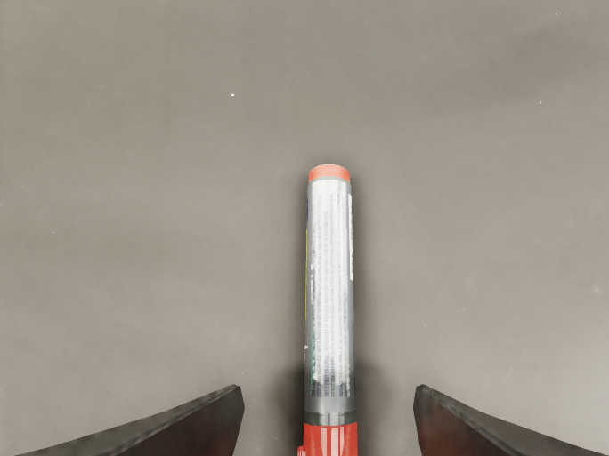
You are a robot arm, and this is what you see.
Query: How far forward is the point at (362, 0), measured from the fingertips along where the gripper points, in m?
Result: The forward offset of the point at (362, 0) from the gripper's fingertips along the tool axis is 0.151 meters.
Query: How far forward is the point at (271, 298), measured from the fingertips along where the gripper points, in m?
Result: The forward offset of the point at (271, 298) from the gripper's fingertips along the tool axis is 0.037 meters.
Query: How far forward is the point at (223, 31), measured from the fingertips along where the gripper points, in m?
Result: The forward offset of the point at (223, 31) from the gripper's fingertips along the tool axis is 0.134 meters.
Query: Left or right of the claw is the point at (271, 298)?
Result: From the hand's current position, the point at (271, 298) is to the left.
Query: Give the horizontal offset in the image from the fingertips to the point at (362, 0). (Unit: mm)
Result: The side-to-side move that centers the gripper on the point at (362, 0) is 15 millimeters to the right.
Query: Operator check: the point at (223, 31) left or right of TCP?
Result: With the gripper as reference, the point at (223, 31) sits to the left.
